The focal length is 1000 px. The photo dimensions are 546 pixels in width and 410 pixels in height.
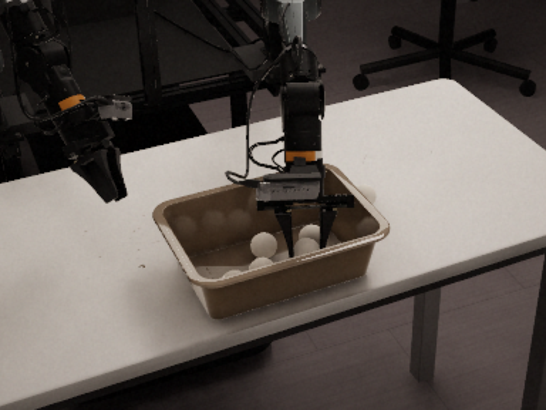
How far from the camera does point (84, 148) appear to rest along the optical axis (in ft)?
4.79

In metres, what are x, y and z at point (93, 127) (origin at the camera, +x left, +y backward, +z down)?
(0.263, -1.473, -0.113)

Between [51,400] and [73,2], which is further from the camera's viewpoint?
[73,2]

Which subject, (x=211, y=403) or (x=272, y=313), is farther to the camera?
(x=211, y=403)

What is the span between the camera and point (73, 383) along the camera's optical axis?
1.34 metres

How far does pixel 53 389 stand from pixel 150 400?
1041mm

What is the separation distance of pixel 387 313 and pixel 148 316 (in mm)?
1234

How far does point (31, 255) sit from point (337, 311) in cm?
49.0

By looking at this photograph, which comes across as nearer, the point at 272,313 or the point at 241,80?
the point at 272,313

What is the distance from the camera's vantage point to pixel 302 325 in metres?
1.53

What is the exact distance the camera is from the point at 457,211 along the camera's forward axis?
164.7 cm

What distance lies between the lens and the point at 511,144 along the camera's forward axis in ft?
5.96

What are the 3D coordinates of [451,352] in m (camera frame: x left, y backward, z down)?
(-0.439, -2.457, 0.362)

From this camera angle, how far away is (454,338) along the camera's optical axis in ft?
8.20

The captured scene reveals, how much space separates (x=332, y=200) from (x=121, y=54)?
33.21 inches

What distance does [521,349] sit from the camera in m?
2.46

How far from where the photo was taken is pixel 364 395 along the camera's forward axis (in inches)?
92.38

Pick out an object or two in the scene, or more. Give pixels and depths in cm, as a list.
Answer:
- white table tennis ball [262,248]: 152.4 cm
